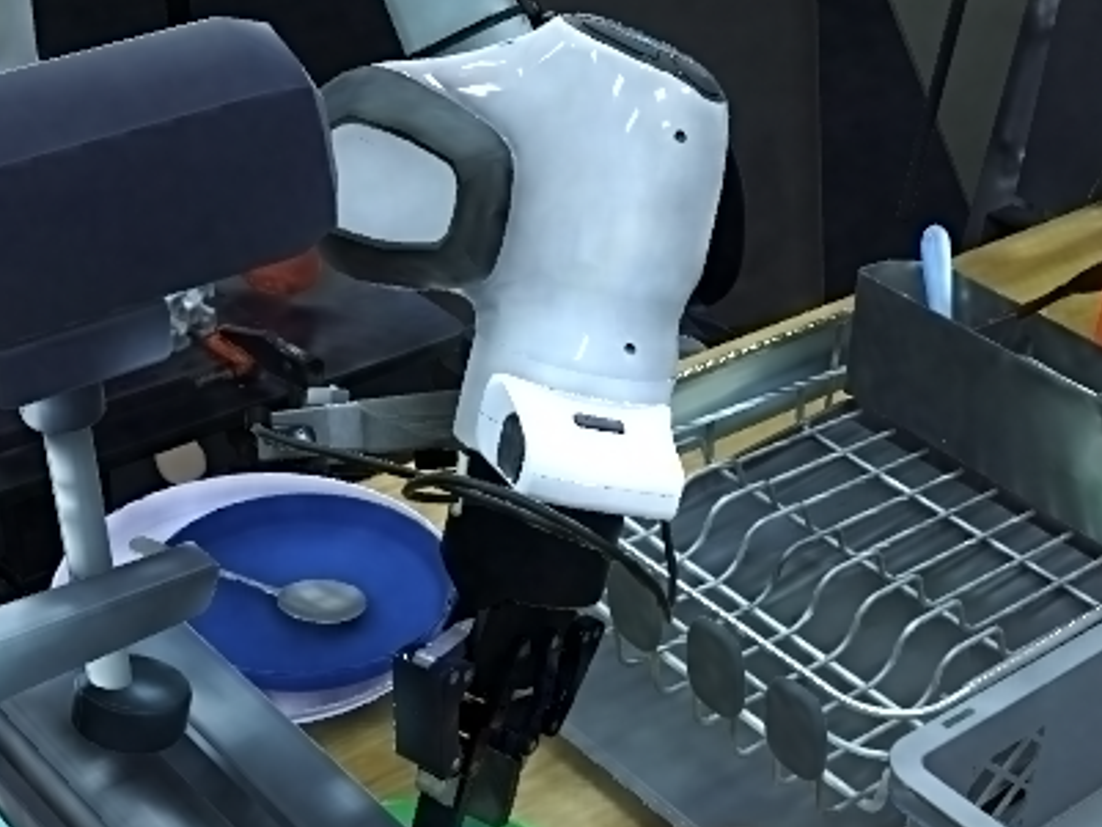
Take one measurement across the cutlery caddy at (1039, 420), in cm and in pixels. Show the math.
True size ≈ 10.6 cm
Opposite edges: (1005, 487), (1084, 335)
Apparent size = √((1084 − 1005)² + (487 − 335)²) = 171 px
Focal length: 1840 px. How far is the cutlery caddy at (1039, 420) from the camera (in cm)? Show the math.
Depth = focal length × true size ÷ apparent size = 1840 × 10.6 ÷ 171 = 114.1 cm
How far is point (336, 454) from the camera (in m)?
0.693
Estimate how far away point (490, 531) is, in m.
0.766
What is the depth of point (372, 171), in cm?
73.5
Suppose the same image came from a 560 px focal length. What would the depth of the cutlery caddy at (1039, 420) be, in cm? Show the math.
Depth = focal length × true size ÷ apparent size = 560 × 10.6 ÷ 171 = 34.7 cm
